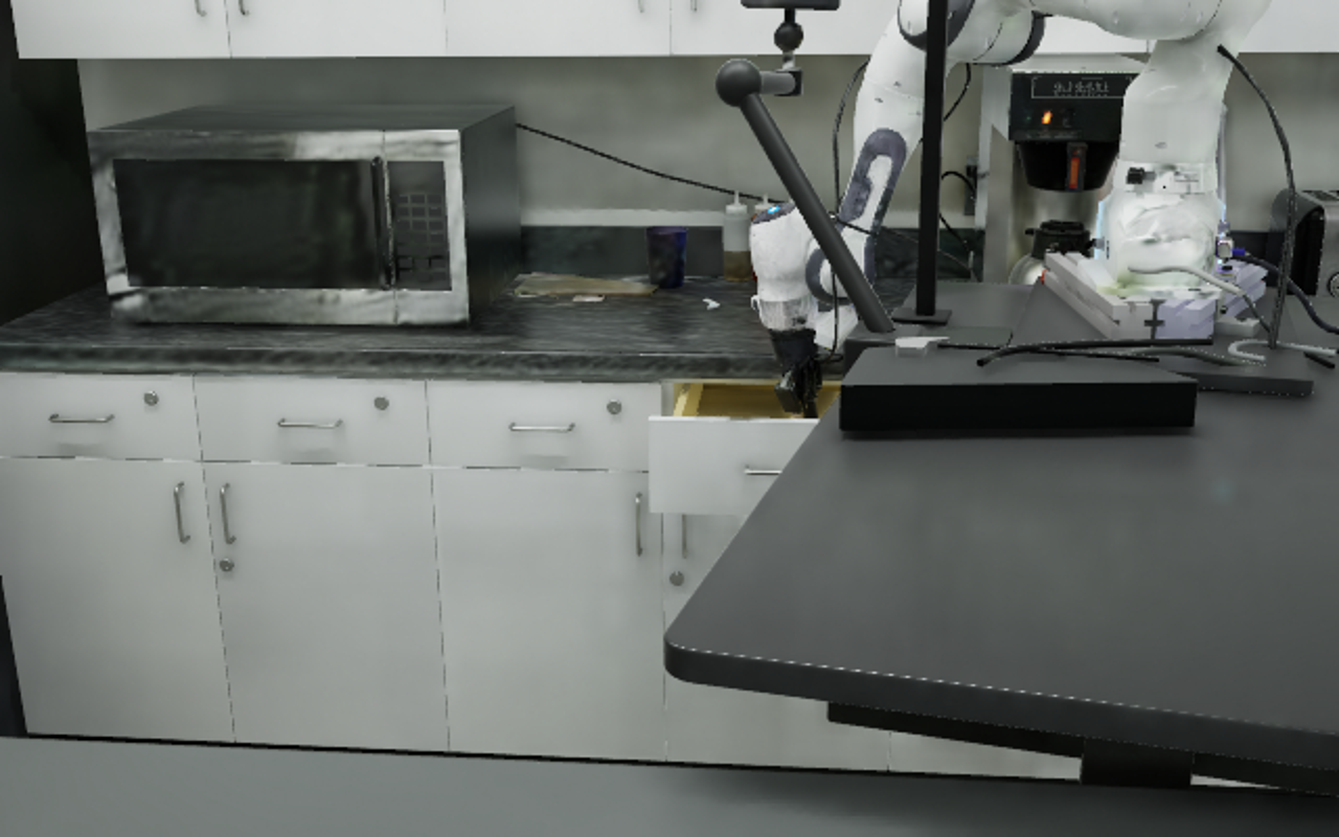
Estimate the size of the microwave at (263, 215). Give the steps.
Actual size ≈ 75.1 cm
Edge pixels: (98, 215), (518, 215)
Apparent size = 518 - 98 = 420 px
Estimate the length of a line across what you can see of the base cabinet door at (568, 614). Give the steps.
Actual size ≈ 39.8 cm
Edge pixels: (441, 614), (664, 614)
Apparent size = 664 - 441 = 223 px
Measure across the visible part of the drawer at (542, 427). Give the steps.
Actual size ≈ 15.7 cm
Edge pixels: (542, 468), (544, 378)
Apparent size = sqrt((544 - 542)^2 + (468 - 378)^2) = 90 px
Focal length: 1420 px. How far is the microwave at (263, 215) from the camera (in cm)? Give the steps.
Depth = focal length * actual size / apparent size = 1420 * 75.1 / 420 = 253.9 cm
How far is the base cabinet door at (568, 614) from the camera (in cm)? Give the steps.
Depth = focal length * actual size / apparent size = 1420 * 39.8 / 223 = 253.4 cm
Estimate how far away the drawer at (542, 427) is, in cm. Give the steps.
Depth = focal length * actual size / apparent size = 1420 * 15.7 / 90 = 247.7 cm
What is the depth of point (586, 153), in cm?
285.7
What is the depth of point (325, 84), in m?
2.867
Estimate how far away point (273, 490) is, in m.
2.480
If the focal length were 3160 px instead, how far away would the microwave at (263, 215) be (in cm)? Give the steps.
Depth = focal length * actual size / apparent size = 3160 * 75.1 / 420 = 565.0 cm
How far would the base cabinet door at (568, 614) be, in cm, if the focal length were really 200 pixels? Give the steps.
Depth = focal length * actual size / apparent size = 200 * 39.8 / 223 = 35.7 cm
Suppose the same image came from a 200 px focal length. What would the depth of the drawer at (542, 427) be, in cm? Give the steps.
Depth = focal length * actual size / apparent size = 200 * 15.7 / 90 = 34.9 cm
